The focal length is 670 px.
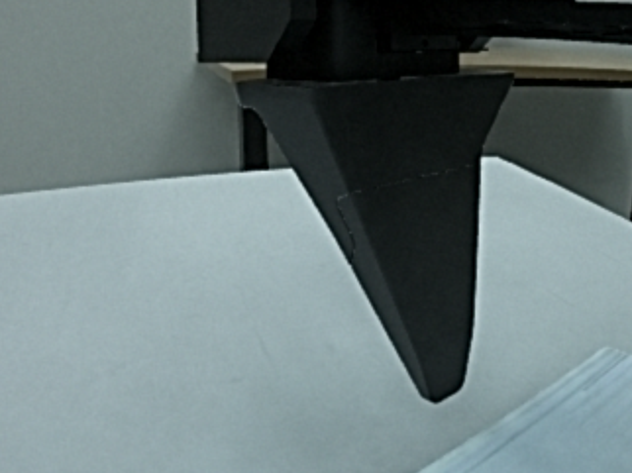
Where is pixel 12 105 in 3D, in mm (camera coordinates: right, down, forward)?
(-894, -385, 1796)

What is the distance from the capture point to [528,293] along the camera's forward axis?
0.24m

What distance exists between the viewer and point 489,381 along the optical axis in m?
0.18

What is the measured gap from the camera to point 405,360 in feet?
0.45

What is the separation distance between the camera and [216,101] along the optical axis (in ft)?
6.43

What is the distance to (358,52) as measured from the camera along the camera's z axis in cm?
11.9

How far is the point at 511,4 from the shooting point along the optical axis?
10.4 cm

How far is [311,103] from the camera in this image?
0.365ft

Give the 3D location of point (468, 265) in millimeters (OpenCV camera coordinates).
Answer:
(33, 6, 140)

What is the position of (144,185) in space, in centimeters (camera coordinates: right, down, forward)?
(-10.6, -3.1, 40.1)

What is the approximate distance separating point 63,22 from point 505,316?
6.078 ft

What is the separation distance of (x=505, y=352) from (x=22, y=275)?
197mm

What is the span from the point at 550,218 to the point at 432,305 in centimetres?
21.3

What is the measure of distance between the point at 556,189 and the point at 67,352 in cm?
29.1

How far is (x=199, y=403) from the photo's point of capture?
6.92 inches

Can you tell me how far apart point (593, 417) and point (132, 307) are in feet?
0.54

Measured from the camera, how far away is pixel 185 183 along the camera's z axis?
15.81 inches

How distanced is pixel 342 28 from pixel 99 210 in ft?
0.88
